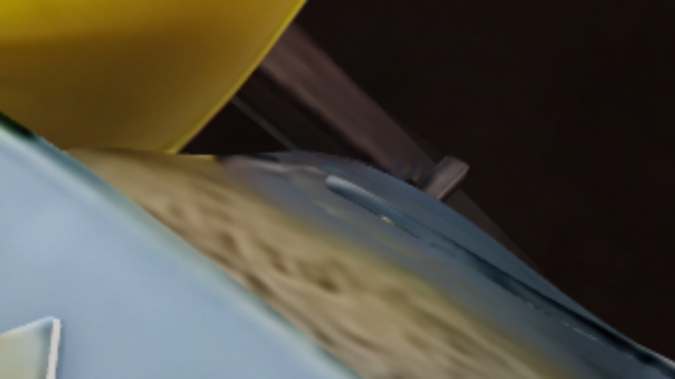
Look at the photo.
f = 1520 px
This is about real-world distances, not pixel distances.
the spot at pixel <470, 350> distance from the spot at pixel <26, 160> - 4in.
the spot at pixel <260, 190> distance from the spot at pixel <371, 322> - 3in.
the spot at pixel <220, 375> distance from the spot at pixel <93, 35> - 5in.
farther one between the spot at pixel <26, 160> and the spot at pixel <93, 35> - The spot at pixel <93, 35>.
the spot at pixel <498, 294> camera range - 16in.
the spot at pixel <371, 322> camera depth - 14in.
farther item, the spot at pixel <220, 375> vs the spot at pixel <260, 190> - The spot at pixel <260, 190>.
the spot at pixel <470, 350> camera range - 14in.
